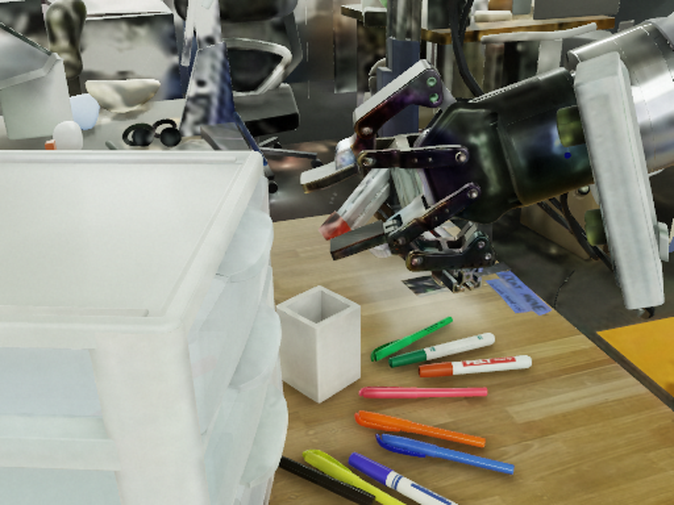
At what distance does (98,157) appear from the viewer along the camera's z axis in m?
0.590

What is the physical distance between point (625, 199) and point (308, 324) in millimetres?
432

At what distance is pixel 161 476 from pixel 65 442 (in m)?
0.054

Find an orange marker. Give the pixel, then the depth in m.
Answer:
(445,434), 0.720 m

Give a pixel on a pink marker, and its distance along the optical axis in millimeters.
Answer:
[473, 392], 782 millimeters

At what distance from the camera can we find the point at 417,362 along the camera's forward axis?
841mm

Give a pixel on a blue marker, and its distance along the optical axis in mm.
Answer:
(454,454), 693 mm

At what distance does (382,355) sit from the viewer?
847 mm

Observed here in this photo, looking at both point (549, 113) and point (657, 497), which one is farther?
point (657, 497)

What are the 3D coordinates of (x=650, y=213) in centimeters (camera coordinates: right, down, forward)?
(17.2, -2.1, 39.7)

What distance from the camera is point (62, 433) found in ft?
1.283

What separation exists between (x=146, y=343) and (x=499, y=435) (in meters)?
0.476

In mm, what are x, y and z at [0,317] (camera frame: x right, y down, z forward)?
(-168, 33, 362)

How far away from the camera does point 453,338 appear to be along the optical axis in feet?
2.925

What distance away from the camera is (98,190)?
0.533m

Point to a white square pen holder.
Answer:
(311, 353)

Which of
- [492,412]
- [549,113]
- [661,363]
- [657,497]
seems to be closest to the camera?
[549,113]

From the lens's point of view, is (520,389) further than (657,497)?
Yes

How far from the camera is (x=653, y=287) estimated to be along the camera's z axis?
0.388 meters

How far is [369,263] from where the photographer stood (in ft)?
3.529

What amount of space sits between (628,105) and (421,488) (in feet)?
1.336
